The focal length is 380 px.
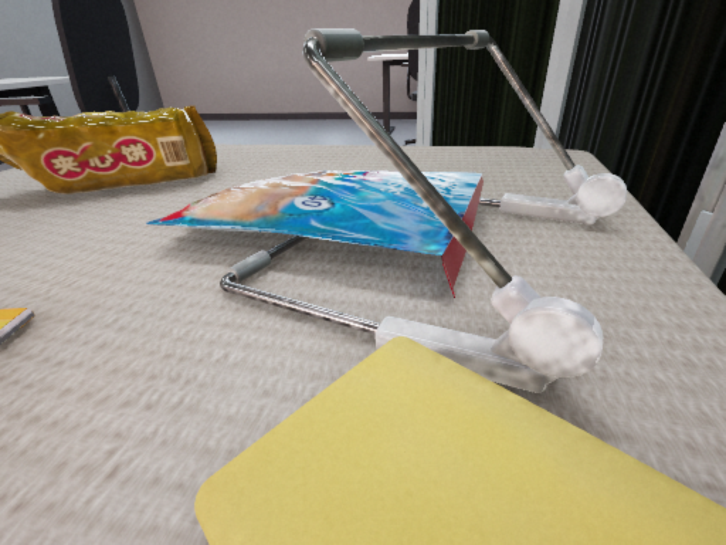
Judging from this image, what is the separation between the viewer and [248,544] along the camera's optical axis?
6.9 cm

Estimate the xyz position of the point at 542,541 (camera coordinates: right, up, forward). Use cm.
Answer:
(3.1, -4.7, 6.7)

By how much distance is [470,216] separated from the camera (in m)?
0.21

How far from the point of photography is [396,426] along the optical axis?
8.8 centimetres

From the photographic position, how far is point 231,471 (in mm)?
81

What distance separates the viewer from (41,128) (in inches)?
11.81

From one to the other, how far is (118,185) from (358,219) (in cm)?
26.8

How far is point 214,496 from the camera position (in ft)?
0.25

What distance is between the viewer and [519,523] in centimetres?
7.0

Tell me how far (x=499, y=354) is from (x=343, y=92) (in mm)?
97

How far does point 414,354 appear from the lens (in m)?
0.11

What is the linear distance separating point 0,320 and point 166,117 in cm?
21.5

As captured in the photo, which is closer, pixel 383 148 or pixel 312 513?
pixel 312 513

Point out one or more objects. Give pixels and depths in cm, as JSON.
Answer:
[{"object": "silver wire stand", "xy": [572, 338], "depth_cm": 11.0}, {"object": "gold biscuit bag", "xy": [129, 138], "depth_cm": 31.9}, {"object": "blue snack bag", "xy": [367, 207], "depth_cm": 20.5}]

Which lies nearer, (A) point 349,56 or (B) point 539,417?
(B) point 539,417

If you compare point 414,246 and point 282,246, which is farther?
point 282,246

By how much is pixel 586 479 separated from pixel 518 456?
0.01m

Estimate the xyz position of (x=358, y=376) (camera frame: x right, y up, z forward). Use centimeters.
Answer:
(-0.1, -2.8, 10.2)
